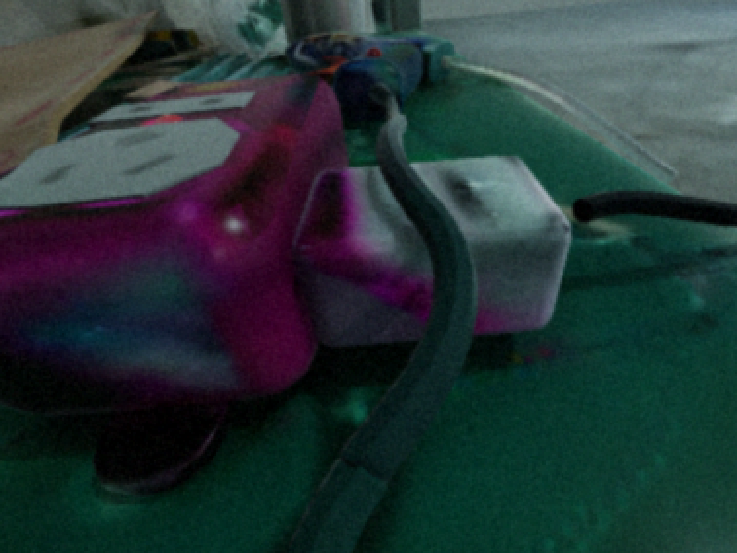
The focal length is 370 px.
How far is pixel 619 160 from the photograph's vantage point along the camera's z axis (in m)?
0.132

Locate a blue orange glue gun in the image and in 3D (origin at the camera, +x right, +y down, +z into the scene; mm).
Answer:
(373, 80), at (5, -92, 185)

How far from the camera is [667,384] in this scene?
59mm

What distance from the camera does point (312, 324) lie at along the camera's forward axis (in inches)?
2.61

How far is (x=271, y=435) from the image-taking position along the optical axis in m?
0.065

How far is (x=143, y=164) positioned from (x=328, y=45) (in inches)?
9.28

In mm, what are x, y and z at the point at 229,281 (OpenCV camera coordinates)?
(-17, 1, 50)

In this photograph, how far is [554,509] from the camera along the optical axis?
48mm

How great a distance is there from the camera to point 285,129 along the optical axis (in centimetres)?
7.9

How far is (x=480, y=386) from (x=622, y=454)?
0.078ft

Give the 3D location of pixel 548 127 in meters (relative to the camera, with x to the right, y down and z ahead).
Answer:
(0.083, -0.066, 0.165)

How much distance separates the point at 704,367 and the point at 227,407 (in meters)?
0.085

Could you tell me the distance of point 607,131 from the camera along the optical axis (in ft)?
0.635

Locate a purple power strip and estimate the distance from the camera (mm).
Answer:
(88, 304), 51 mm

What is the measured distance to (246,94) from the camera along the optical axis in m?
0.101

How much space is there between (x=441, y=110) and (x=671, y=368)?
17.8 cm

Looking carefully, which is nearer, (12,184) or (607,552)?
(607,552)
